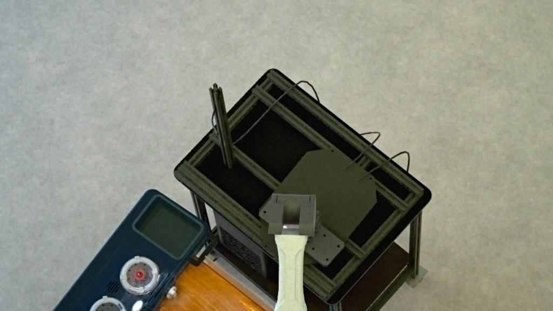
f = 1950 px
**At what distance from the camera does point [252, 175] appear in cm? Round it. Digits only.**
449

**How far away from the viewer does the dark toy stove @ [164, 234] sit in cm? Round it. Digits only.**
440

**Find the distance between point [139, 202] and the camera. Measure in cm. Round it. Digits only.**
440

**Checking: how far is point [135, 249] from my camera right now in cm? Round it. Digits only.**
436

